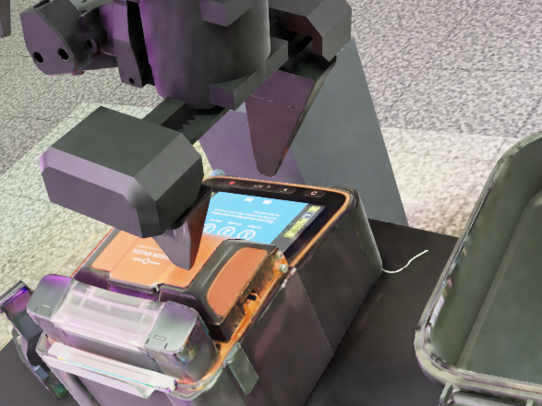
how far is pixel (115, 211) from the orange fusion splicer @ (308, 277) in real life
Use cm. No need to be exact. 20 cm
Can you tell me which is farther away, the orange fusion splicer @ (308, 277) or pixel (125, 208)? the orange fusion splicer @ (308, 277)
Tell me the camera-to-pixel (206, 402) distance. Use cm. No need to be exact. 44 cm
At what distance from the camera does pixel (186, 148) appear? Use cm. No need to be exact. 34 cm
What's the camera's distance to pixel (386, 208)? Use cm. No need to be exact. 98 cm
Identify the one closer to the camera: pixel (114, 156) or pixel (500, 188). pixel (114, 156)
